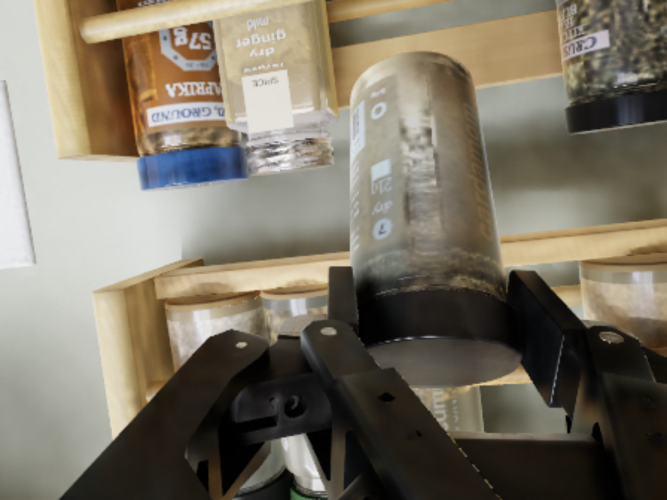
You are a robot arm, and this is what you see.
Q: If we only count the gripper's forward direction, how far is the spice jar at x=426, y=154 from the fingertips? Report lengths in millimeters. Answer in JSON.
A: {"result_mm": 15}
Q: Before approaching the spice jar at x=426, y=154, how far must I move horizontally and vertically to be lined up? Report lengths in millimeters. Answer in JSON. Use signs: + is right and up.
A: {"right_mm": 0, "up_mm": 40}
